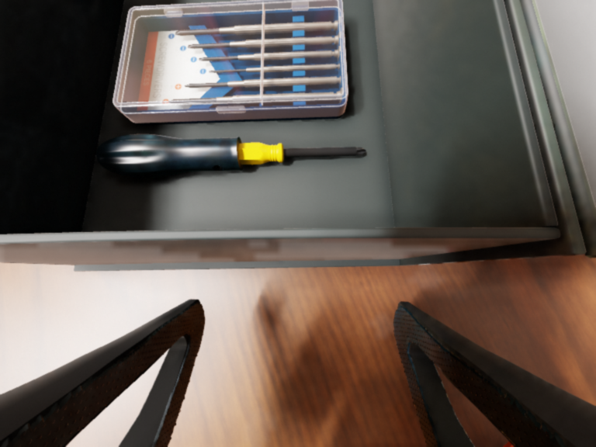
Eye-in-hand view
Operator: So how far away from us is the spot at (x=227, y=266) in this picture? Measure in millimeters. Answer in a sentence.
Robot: The spot at (x=227, y=266) has a depth from the camera of 125 mm.
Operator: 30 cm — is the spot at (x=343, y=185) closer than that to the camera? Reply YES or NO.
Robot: YES
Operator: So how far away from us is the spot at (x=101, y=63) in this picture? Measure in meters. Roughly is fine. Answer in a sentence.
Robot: In camera coordinates, the spot at (x=101, y=63) has a depth of 0.14 m.
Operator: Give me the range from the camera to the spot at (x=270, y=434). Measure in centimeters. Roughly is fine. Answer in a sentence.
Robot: The estimated depth of the spot at (x=270, y=434) from the camera is 11 cm.
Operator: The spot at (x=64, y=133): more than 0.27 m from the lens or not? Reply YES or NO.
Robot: NO
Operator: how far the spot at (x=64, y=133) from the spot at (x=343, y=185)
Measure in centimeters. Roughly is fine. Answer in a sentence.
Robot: The Euclidean distance from the spot at (x=64, y=133) to the spot at (x=343, y=185) measures 15 cm.
